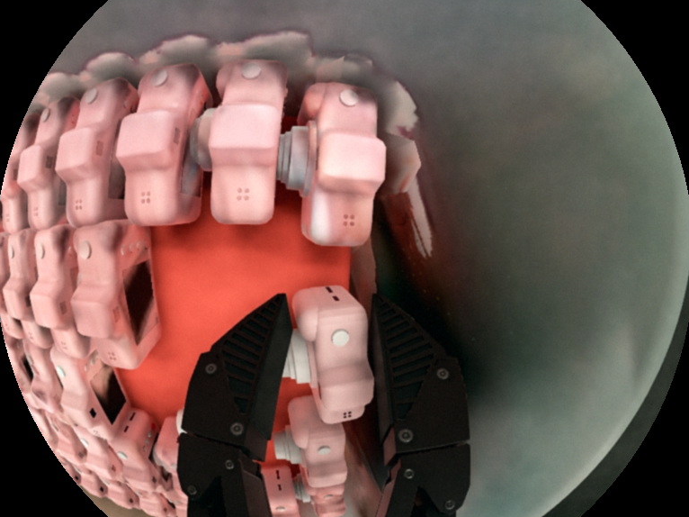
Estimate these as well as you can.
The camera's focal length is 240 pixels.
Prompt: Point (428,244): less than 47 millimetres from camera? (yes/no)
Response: no

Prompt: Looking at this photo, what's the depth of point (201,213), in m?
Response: Estimated at 0.129 metres.

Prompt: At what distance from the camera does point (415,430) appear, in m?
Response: That's 0.058 metres.

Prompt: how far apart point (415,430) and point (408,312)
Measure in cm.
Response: Just about 7.2 centimetres.

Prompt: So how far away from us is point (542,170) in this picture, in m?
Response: Roughly 0.058 metres.

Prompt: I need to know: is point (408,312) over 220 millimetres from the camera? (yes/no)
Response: no

